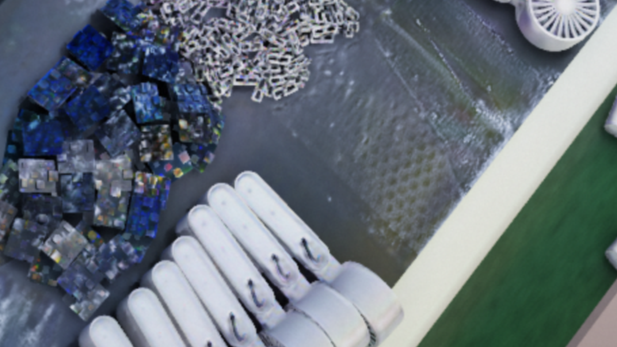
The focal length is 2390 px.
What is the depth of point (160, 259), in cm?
188.8
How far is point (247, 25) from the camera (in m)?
1.961
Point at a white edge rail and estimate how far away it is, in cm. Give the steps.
Position in the image: (597, 71)
Edge pixels: (500, 152), (540, 182)
Span in pixels = sqrt((540 - 500)^2 + (182 - 152)^2) = 50 px
Real span: about 4.5 cm
Distance from the camera = focal length * real span / span in pixels = 2390 * 4.5 / 50 = 215.1 cm
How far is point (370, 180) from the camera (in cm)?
198.3
